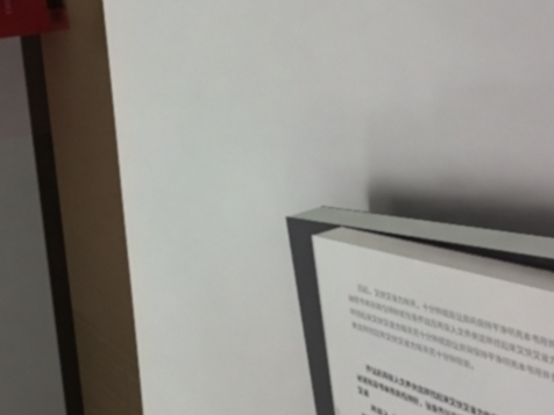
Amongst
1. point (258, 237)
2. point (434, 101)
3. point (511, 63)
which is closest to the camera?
point (511, 63)

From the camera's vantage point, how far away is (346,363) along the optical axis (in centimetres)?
40.6

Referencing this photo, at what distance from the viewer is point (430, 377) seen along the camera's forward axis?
0.364 meters

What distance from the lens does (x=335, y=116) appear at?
47.0 cm

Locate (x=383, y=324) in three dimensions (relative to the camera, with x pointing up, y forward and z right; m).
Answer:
(-0.043, 0.379, 0.039)

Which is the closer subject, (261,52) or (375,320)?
(375,320)

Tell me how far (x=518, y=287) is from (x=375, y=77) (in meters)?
0.152

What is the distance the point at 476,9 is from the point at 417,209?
0.093 meters

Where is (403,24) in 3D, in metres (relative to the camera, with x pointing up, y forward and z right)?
(0.075, 0.420, 0.052)

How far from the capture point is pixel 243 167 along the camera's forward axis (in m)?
0.547

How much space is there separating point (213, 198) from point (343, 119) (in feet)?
0.451

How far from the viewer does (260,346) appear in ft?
1.884

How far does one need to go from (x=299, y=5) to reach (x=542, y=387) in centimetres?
22.8

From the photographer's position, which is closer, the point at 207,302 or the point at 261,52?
the point at 261,52

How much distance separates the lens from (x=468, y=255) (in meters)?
0.352

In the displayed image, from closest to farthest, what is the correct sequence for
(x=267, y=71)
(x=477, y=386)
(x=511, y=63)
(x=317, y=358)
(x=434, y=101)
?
(x=477, y=386), (x=511, y=63), (x=434, y=101), (x=317, y=358), (x=267, y=71)

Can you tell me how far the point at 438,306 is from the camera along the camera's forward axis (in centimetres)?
35.0

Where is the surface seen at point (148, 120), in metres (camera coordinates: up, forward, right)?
(0.054, 0.627, -0.079)

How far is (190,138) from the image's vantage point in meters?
0.588

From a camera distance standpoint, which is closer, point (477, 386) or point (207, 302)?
point (477, 386)

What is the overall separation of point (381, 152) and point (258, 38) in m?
0.100

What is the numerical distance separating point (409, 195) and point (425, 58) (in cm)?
6.1

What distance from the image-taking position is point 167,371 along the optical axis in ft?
2.246
